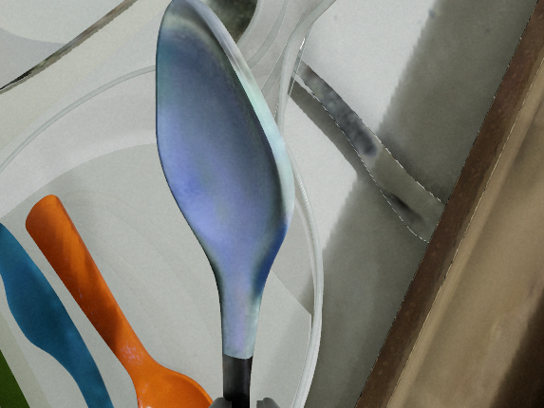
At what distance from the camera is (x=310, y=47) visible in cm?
26.5

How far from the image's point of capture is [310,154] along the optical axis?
256mm

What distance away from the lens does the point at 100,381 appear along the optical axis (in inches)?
10.29

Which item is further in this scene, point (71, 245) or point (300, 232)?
point (71, 245)

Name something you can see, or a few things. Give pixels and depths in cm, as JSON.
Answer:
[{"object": "blue knife", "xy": [43, 308], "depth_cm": 28.2}, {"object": "orange spoon", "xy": [159, 389], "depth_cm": 25.1}, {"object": "small light blue spoon", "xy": [219, 130], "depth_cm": 9.1}, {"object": "metal spoon", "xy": [410, 194], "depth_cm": 23.4}]

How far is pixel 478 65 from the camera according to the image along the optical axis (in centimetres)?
23.8

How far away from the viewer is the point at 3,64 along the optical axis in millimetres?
269

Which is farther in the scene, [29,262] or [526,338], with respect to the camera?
[29,262]

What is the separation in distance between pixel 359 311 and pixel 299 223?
4.3 centimetres

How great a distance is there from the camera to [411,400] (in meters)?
0.218

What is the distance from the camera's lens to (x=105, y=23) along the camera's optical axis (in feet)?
0.933

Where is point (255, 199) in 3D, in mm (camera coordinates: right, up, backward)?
(-3, 1, -94)

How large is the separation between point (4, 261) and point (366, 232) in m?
0.181

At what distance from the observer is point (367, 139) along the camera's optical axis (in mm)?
238

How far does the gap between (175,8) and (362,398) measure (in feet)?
0.452

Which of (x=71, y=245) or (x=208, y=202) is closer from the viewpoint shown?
(x=208, y=202)

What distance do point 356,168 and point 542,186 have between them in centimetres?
6.8

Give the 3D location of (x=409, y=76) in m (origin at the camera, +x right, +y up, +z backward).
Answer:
(0.055, 0.051, -0.247)
